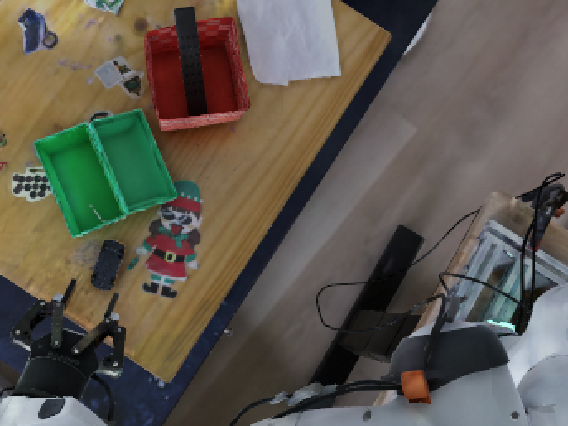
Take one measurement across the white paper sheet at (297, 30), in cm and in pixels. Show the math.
True span ≈ 13.3 cm
Edges: (246, 39), (334, 25)
Span in the image = √((334 - 246)² + (39 - 25)²) = 89 px
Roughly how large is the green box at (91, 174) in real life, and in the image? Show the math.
True span ≈ 15.5 cm
Edges: (51, 191), (157, 149)
Span in the image = √((157 - 51)² + (191 - 149)²) = 114 px
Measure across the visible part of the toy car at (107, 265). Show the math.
True span ≈ 7.1 cm
Edges: (99, 290), (116, 240)
Span in the image = √((116 - 99)² + (290 - 240)²) = 53 px
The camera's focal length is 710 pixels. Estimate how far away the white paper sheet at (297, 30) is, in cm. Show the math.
Depth = focal length · true span / span in the image = 710 · 13.3 / 89 = 106.1 cm
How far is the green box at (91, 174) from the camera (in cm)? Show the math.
Depth = focal length · true span / span in the image = 710 · 15.5 / 114 = 96.5 cm
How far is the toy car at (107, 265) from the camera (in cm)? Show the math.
Depth = focal length · true span / span in the image = 710 · 7.1 / 53 = 95.1 cm
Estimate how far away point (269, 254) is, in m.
1.540
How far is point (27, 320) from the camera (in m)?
0.858
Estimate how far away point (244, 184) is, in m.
1.011
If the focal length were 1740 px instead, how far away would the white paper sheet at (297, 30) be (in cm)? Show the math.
Depth = focal length · true span / span in the image = 1740 · 13.3 / 89 = 260.0 cm
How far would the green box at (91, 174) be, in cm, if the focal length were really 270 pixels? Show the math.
Depth = focal length · true span / span in the image = 270 · 15.5 / 114 = 36.7 cm
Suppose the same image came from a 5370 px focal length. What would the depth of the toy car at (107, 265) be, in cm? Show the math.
Depth = focal length · true span / span in the image = 5370 · 7.1 / 53 = 719.4 cm
